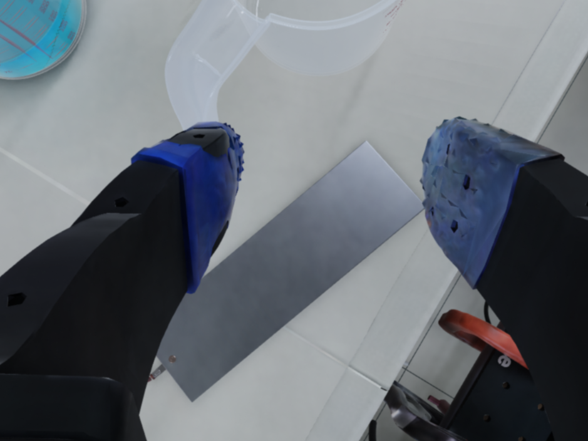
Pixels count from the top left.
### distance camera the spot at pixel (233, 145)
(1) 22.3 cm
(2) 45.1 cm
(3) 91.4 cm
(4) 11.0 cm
(4)

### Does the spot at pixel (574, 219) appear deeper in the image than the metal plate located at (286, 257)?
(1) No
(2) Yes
(1)

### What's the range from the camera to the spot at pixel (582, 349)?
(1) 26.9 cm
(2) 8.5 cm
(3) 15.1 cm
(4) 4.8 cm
(2)

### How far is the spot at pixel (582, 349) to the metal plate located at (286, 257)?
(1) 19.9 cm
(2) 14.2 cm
(1)

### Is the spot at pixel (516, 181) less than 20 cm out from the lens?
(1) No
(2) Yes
(2)

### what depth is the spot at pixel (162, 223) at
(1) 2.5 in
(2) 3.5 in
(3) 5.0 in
(2)

